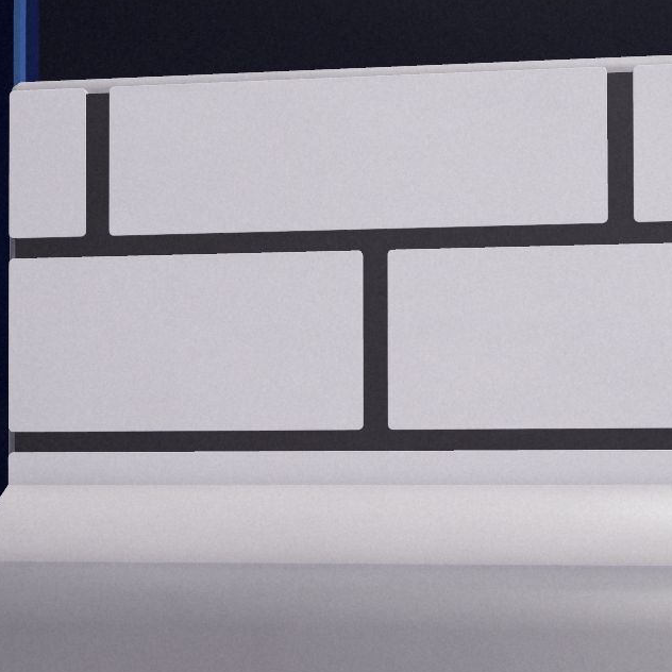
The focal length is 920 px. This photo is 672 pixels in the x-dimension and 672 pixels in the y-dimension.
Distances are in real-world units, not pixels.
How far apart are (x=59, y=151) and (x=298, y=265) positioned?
0.04m

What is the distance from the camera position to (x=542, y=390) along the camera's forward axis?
0.14 meters

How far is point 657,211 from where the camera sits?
136mm

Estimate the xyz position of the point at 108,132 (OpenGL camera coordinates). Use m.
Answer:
(-0.035, 0.031, -0.153)

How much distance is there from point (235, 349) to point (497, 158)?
49 mm

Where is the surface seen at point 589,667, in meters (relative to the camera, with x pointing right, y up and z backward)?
(0.033, -0.043, -0.112)

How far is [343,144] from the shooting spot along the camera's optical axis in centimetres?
14.6

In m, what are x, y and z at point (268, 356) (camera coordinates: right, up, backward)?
(-0.010, -0.003, -0.144)

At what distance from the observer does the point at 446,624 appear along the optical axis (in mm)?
118

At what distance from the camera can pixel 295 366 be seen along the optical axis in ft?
0.47

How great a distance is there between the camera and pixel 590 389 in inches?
5.28

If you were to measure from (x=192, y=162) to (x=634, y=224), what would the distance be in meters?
0.07

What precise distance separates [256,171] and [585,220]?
0.05 m

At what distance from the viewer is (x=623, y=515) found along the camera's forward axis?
127 mm

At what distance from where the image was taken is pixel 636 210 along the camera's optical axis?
137mm

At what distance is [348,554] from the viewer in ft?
0.43
